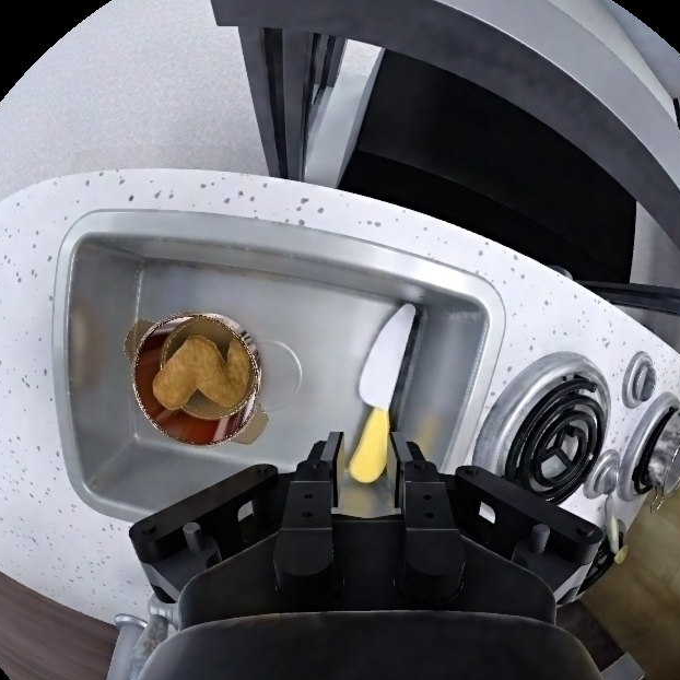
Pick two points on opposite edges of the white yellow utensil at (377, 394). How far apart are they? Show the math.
True size ≈ 12.7 cm
Edges: (361, 482), (393, 316)
Size in the image = sqrt((393 - 361)^2 + (482 - 316)^2) = 169 px
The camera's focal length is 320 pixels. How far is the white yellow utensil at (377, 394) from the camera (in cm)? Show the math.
Depth = focal length * true size / size in the image = 320 * 12.7 / 169 = 24.0 cm
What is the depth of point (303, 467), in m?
0.111
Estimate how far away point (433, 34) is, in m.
0.068
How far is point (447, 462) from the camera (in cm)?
18.3
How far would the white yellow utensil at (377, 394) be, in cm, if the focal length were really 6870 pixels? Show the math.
Depth = focal length * true size / size in the image = 6870 * 12.7 / 169 = 516.3 cm
